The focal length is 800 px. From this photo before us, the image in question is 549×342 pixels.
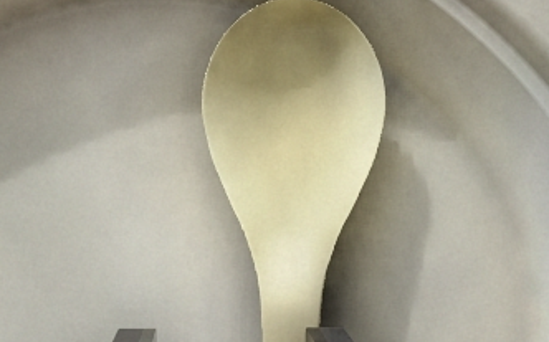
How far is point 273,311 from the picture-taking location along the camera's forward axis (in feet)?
0.522

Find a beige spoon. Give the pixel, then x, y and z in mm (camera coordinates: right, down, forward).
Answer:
(318, 80), at (9, -19, 169)

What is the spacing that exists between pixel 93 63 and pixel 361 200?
0.215 ft

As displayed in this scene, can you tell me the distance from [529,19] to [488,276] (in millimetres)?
56

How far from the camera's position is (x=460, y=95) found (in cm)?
17.0

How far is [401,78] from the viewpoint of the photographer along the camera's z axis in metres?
0.174

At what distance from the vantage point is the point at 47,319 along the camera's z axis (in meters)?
0.171

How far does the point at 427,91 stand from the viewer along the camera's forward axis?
0.173 metres

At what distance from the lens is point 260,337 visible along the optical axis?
17.4 centimetres

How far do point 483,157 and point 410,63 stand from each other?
25mm

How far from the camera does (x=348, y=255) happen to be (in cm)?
17.5

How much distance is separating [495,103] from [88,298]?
9.5cm

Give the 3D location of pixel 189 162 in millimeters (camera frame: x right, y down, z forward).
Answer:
(-19, -2, 172)

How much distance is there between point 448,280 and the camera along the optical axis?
177mm

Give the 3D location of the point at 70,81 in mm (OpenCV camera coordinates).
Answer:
(-45, -19, 170)
